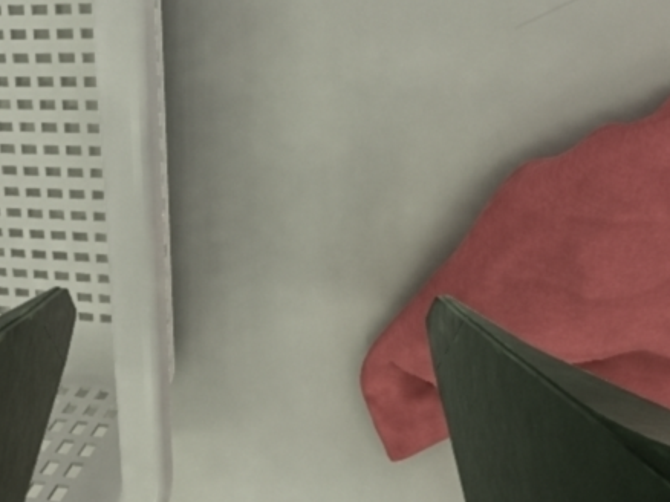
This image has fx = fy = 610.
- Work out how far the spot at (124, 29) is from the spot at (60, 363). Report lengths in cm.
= 10.4
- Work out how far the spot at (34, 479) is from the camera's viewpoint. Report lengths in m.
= 0.256
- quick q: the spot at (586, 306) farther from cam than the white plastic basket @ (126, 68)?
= yes
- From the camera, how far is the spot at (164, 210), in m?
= 0.287
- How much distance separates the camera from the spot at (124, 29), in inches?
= 7.1
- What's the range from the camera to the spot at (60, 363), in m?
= 0.134
